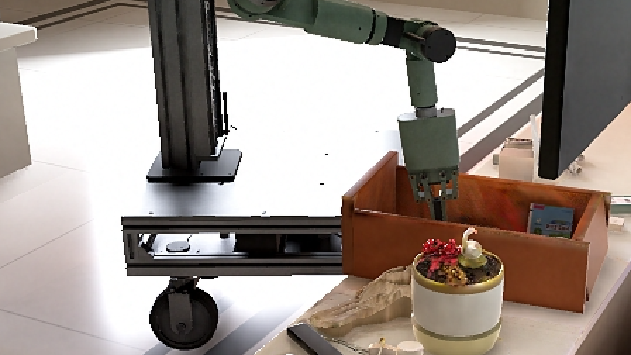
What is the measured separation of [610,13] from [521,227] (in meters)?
0.74

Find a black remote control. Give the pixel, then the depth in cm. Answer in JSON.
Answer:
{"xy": [302, 338], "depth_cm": 165.0}

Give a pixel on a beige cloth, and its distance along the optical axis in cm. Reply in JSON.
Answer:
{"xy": [373, 297], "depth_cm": 173.0}

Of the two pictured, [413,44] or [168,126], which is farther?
[168,126]

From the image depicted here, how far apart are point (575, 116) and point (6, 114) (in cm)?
252.7

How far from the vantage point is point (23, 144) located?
3500mm

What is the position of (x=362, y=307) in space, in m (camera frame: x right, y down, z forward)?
(0.076, 0.210, 1.722)

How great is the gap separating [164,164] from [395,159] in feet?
2.02

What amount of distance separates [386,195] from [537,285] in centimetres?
37.1

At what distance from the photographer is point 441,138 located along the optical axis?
1817 millimetres

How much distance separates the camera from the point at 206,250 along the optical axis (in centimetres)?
233.3

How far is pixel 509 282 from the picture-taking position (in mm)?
1758

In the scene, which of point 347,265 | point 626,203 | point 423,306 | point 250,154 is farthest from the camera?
point 250,154

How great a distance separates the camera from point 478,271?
1.60 meters

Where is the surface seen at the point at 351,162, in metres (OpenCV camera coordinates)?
(0.082, -0.034, 2.451)

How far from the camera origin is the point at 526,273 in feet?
5.71

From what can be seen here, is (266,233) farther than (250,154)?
No

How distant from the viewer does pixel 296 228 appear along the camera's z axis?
2.19 metres

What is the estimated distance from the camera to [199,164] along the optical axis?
240.3 centimetres
